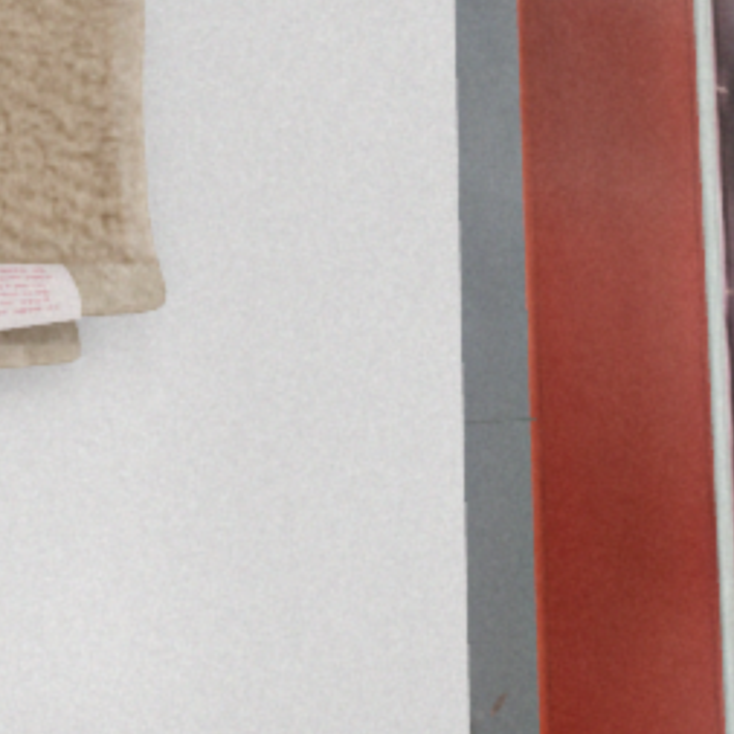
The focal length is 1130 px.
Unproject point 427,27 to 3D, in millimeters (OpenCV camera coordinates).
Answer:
(26, -141, 464)

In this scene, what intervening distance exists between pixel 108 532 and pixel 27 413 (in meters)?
0.05

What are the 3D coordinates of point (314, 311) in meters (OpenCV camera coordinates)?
(-0.019, -0.020, 0.409)

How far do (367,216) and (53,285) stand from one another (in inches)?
6.46

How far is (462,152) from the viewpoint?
1.97 m

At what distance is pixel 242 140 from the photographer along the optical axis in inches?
14.88

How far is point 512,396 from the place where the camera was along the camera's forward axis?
6.848ft

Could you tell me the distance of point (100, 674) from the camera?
33.5cm

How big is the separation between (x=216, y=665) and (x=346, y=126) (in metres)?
0.20

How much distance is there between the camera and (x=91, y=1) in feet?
1.01

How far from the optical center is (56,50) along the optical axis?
0.30 m

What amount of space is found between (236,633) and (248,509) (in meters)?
0.04

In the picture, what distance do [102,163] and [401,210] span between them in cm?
16.4

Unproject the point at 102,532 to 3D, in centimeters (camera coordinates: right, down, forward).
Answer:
(-7.8, 4.9, 33.5)

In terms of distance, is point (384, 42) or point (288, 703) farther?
point (384, 42)

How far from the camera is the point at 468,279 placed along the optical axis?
1976 millimetres

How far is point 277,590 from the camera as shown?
15.57 inches

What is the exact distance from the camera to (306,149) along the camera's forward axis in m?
0.40

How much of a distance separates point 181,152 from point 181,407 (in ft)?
0.27
